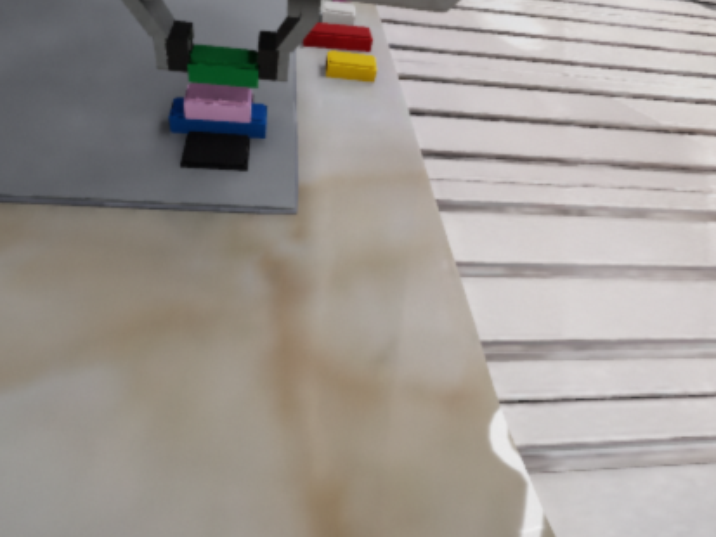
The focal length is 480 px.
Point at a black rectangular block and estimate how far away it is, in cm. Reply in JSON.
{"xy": [229, 144], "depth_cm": 24.4}
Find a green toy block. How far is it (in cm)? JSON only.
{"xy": [236, 61], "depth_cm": 22.2}
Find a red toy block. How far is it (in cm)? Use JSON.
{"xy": [356, 35], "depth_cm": 33.2}
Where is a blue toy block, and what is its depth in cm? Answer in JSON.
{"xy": [181, 123], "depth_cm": 24.3}
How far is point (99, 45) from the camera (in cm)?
29.3
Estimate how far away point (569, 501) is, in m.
0.159
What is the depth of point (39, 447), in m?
0.146
